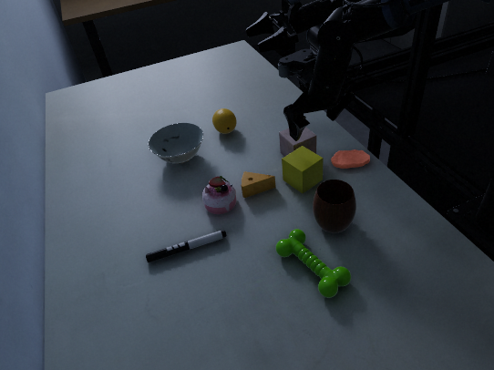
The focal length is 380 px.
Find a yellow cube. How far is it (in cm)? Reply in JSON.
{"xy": [301, 169], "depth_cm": 74.9}
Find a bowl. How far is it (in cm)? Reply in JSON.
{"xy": [181, 147], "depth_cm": 92.9}
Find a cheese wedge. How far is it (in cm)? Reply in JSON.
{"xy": [252, 186], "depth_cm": 77.7}
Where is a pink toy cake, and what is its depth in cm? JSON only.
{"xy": [214, 196], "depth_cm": 75.1}
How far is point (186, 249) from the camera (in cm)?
69.5
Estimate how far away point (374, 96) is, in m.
1.074
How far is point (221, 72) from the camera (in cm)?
123.1
